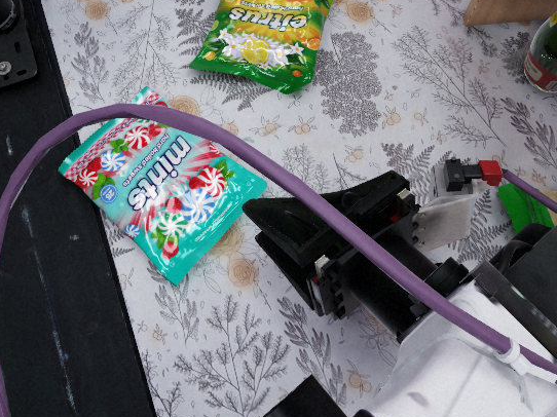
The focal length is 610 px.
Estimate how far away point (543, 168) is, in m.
0.617
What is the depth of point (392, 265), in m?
0.222
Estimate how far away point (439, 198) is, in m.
0.463
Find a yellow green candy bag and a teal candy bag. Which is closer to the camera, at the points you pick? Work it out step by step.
Yellow green candy bag: at (257, 9), depth ~ 68.9 cm
Teal candy bag: at (180, 216), depth ~ 59.5 cm
Compare the depths: 59.5 < 68.9
Closer to the camera: teal candy bag
